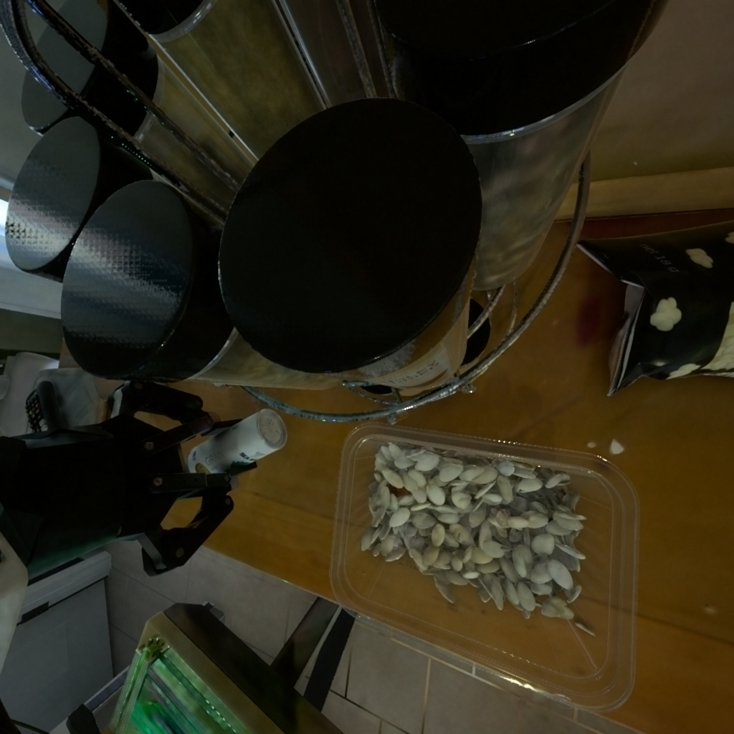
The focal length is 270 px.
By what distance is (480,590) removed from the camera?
211mm

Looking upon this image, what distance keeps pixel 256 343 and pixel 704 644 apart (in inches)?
13.80

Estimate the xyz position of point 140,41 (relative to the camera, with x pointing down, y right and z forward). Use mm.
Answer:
(-96, -67, 80)

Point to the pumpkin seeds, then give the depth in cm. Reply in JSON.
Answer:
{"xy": [378, 520], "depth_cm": 22.0}

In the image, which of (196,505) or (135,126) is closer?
(135,126)

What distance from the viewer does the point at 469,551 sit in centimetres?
21.1

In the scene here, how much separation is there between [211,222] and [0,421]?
207.2cm

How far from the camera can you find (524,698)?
93.3 centimetres

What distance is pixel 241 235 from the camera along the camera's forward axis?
48 mm

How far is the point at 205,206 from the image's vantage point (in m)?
0.077

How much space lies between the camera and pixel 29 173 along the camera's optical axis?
7.8 cm

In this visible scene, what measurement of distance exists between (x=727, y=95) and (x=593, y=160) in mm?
54

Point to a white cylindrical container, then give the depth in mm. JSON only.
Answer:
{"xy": [213, 452], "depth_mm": 254}

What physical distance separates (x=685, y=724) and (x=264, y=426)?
0.374 meters

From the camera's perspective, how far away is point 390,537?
23.8 centimetres

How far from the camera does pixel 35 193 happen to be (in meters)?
0.076

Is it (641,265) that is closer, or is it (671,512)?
(641,265)

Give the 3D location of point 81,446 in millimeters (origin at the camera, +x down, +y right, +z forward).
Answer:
(43, -153, 145)

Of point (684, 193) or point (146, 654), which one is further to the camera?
point (146, 654)
